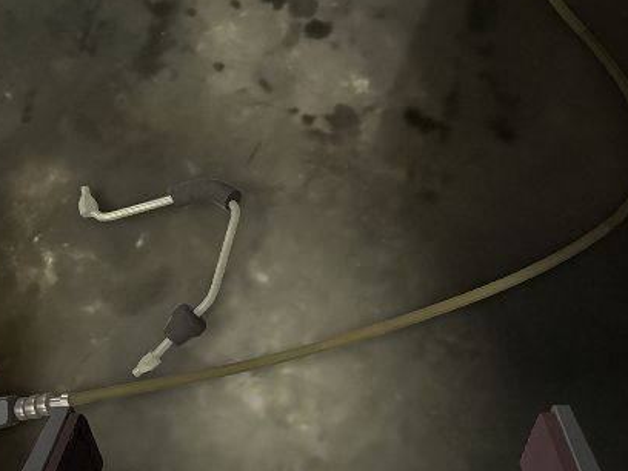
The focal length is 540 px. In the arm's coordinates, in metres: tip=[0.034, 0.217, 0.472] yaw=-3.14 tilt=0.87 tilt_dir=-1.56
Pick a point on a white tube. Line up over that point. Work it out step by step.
White tube: at (190, 324)
Spot straight below the gripper: (324, 384)
Offset right in the picture ~ -0.121 m
Offset up in the picture ~ 0.054 m
Picture right, in the arm's axes = (cos(yaw), sin(yaw)) = (cos(-3.14), sin(-3.14)) = (-1.000, -0.002)
Picture up, in the arm's axes = (-sin(yaw), cos(yaw)) = (0.002, -1.000)
Move = offset right * picture right + offset up * picture up = -0.121 * (-1.000, -0.002) + 0.054 * (0.002, -1.000) = (0.121, -0.054) m
Target = tip + move = (0.034, 0.217) + (0.121, -0.054) = (0.155, 0.163) m
Length of the move = sqrt(0.121**2 + (-0.054)**2) = 0.133 m
Lined up to begin with (within 0.02 m)? 0.133 >= 0.02, so no
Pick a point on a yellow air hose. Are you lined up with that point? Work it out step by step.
Yellow air hose: at (391, 327)
Spot straight below the gripper: (324, 384)
Offset right in the picture ~ 0.066 m
Offset up in the picture ~ 0.055 m
Picture right, in the arm's axes = (cos(yaw), sin(yaw)) = (cos(-3.14), sin(-3.14)) = (-1.000, -0.002)
Picture up, in the arm's axes = (-sin(yaw), cos(yaw)) = (0.002, -1.000)
Move = offset right * picture right + offset up * picture up = 0.066 * (-1.000, -0.002) + 0.055 * (0.002, -1.000) = (-0.066, -0.055) m
Target = tip + move = (0.034, 0.217) + (-0.066, -0.055) = (-0.032, 0.162) m
Length of the move = sqrt((-0.066)**2 + (-0.055)**2) = 0.086 m
Lined up (within 0.02 m)? 0.086 >= 0.02, so no
